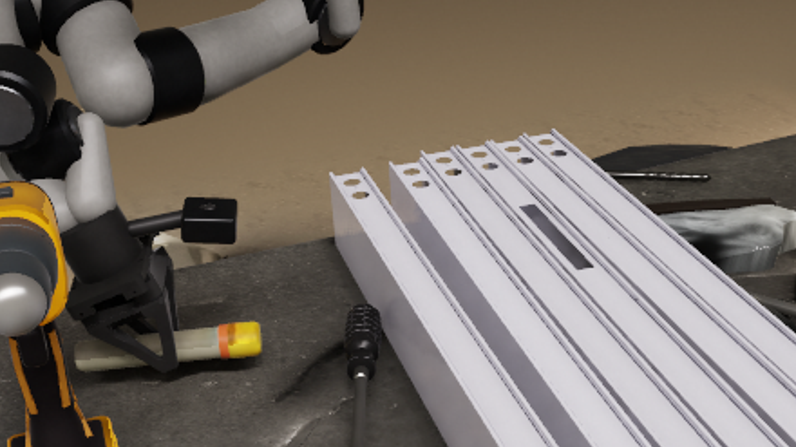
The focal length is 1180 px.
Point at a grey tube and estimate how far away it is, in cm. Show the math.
Pixel: (214, 346)
Endpoints: (175, 347), (260, 337)
Apparent size = √((260 - 175)² + (347 - 337)²) = 86 px
Actual size ≈ 6.9 cm
Distance = focal length × actual size / apparent size = 1180 × 6.9 / 86 = 94.7 cm
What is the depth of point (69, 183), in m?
0.893
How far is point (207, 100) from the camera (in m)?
1.198
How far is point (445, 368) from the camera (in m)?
0.855
